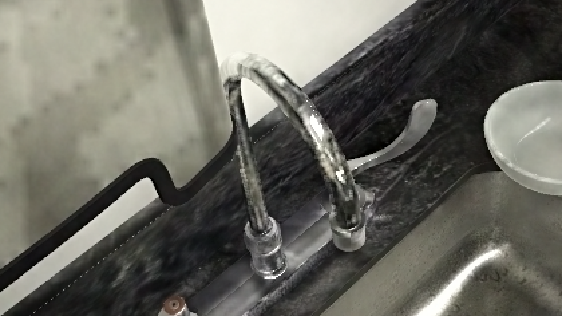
1. The spot at (403, 190) and the spot at (125, 284): which is further from the camera? Tell me briefly.
Probably the spot at (403, 190).
2. what depth is the spot at (220, 135) at
Report lengths in centimetres. Answer in a sentence.
That's 36.9 centimetres.
3. From the viewpoint of this shot, is the white bowl at (542, 127) under 100 centimetres away? (Y/N)
Y.
4. From the camera, how far is the faucet lever at (169, 313)? Report lengths in centimetres. Answer in a sentence.
The depth is 62.6 centimetres.
5. Which sits closer to the camera, the faucet handle at (411, 135) or the spot at (418, 89), in this frame? Answer in a sentence.
That's the faucet handle at (411, 135).
6. From the white bowl at (542, 127), how far is the faucet handle at (411, 135)? Report lengths in centimetres. Answer in a sentence.
I'd say 16.2 centimetres.
7. What's the camera depth reading for the spot at (166, 66)? Report lengths in centimetres. Tell me briefly.
31.7 centimetres or so.
8. What's the difference between how far the spot at (394, 194) is and how far the spot at (153, 172) is from the camera? Report lengths in centimetres. Answer in a sentence.
The spot at (394, 194) is farther by 43.0 centimetres.
